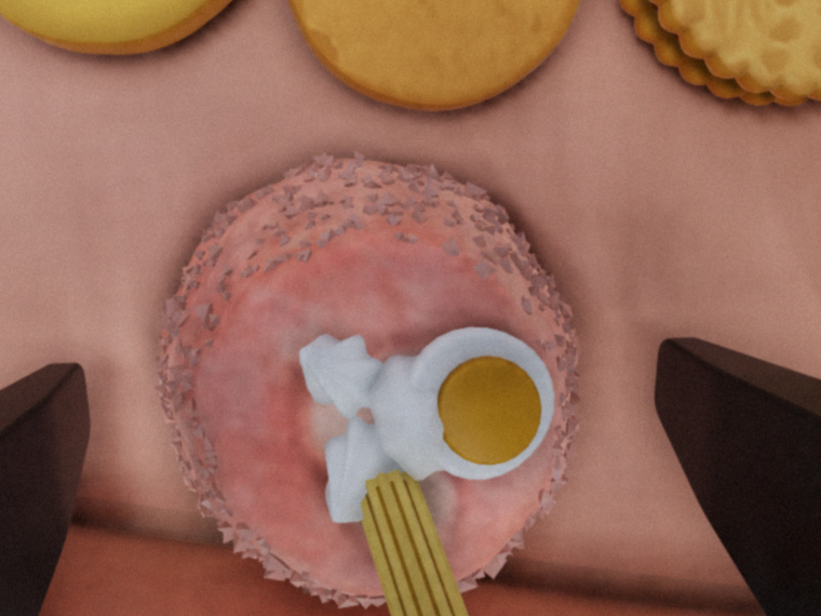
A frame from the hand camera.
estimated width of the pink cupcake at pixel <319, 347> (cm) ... 5.1
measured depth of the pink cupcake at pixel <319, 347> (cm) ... 8.7
